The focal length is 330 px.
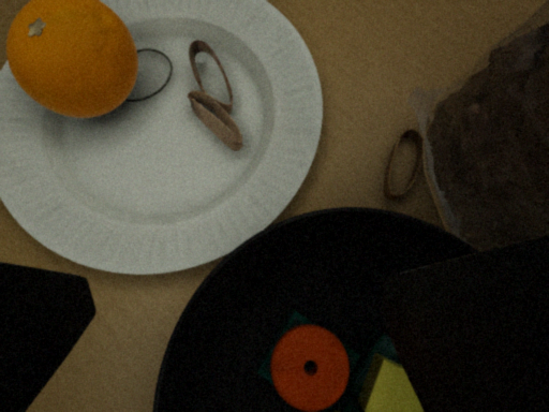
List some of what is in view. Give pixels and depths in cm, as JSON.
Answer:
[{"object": "rubber band", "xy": [389, 196], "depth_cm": 22.3}, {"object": "orange fruit", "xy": [50, 41], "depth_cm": 18.4}, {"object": "orange ring block", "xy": [313, 397], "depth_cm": 15.6}]

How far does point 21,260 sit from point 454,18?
0.369 metres

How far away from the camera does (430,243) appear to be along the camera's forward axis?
0.525 ft

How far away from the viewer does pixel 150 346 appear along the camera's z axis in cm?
20.3

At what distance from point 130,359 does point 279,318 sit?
0.094 metres

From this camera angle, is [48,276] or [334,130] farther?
[334,130]

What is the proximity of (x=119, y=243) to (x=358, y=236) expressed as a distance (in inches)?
5.67

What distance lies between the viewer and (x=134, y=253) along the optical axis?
0.660 ft

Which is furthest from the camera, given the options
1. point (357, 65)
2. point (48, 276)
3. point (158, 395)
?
point (357, 65)

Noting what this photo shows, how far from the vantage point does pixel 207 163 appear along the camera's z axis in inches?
9.19

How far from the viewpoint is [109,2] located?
0.251 metres

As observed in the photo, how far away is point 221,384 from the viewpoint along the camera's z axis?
0.180 meters

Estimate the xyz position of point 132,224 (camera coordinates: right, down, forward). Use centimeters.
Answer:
(-9.1, 1.2, 21.2)

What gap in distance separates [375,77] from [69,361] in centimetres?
28.5

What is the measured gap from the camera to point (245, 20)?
24.4 cm

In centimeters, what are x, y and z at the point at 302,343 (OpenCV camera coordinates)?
(1.4, 6.7, 16.2)

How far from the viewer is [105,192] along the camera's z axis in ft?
0.746

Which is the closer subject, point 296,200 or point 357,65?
point 296,200
